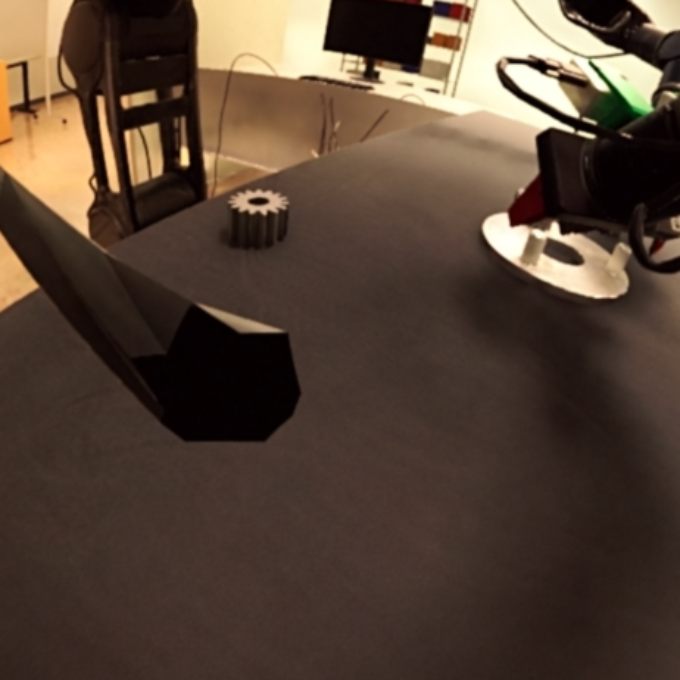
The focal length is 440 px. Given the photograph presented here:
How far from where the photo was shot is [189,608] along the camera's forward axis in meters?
0.118

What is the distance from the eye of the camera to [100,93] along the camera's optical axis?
481 mm

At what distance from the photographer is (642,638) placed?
110mm

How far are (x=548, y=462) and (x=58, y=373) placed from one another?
0.234 meters

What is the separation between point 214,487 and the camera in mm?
154

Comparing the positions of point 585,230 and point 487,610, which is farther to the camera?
point 585,230

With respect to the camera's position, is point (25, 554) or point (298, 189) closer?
point (25, 554)

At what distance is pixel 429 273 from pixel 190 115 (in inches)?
20.19

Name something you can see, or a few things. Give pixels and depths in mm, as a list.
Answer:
- silver gear [259,211]: 275 mm
- silver plate [595,284]: 296 mm

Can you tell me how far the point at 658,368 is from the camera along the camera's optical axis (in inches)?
9.39

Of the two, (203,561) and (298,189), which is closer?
(203,561)

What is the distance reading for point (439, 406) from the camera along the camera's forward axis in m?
0.198

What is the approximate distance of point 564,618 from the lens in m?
0.121

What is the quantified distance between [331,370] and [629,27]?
62.1 centimetres

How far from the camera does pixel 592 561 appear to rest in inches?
5.44

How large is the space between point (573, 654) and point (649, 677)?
0.120 feet

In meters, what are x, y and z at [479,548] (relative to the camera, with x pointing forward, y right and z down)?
(0.144, 0.050, 0.078)

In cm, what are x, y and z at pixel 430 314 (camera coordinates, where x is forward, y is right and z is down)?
(25.3, 5.3, -1.5)
